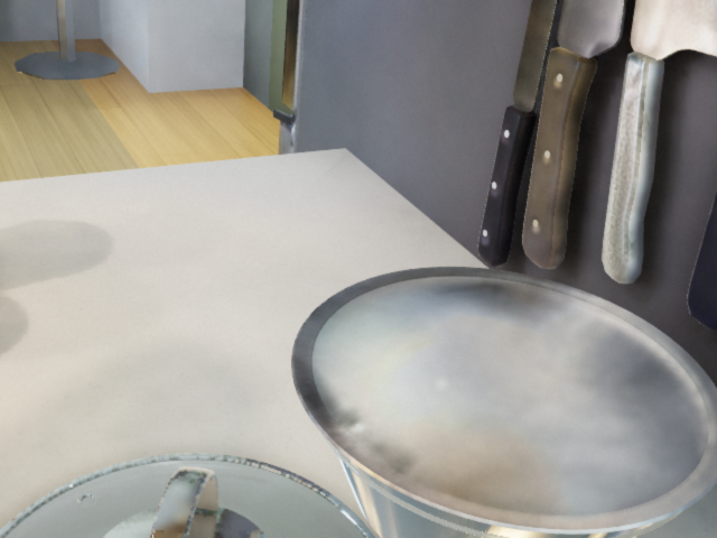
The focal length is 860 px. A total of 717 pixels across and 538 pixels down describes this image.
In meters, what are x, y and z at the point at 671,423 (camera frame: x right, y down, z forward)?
(0.126, 0.062, 0.347)

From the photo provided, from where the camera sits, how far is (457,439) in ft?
1.056

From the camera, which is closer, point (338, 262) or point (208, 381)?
point (208, 381)

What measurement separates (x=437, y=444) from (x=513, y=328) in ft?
0.259

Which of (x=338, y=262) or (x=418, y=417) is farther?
(x=338, y=262)

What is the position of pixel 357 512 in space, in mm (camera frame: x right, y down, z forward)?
(0, 113, 397)

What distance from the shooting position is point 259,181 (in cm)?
72.1

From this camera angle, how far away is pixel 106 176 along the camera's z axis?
27.56 inches

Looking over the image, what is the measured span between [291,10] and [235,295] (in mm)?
474

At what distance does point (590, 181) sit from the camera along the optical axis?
1.683 ft

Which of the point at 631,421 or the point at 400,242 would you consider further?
the point at 400,242

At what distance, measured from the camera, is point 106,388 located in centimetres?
45.9

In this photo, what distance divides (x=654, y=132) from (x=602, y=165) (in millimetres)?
58

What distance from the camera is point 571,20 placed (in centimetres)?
48.2

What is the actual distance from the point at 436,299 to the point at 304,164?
0.386 metres

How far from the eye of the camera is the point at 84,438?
0.423 metres

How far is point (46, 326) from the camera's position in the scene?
1.654ft
